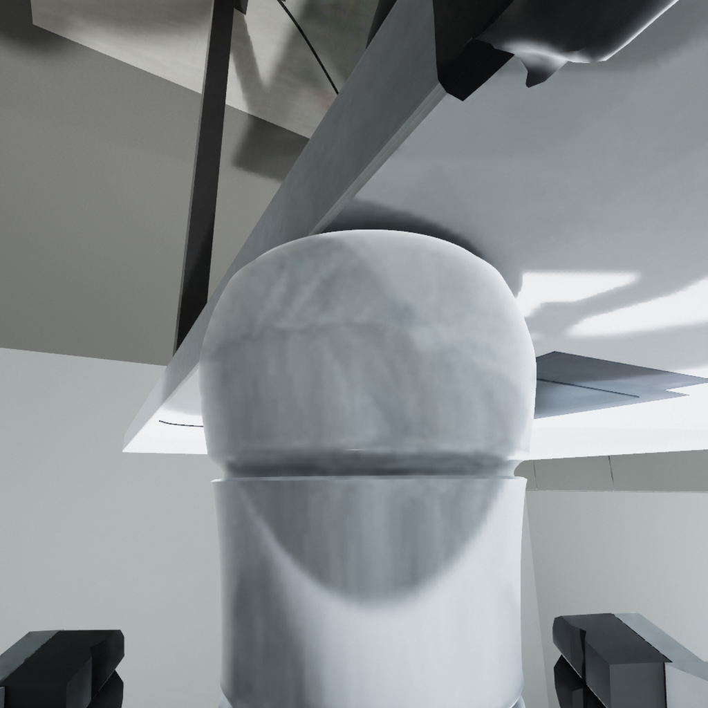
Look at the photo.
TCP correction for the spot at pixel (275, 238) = 0.6 inches left, 3.2 inches up
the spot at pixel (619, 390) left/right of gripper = Right
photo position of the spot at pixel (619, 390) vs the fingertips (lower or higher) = Higher
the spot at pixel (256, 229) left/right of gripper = Left
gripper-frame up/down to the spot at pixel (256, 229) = 3.5 inches up
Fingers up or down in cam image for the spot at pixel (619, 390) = Up
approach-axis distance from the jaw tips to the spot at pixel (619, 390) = 4.7 inches
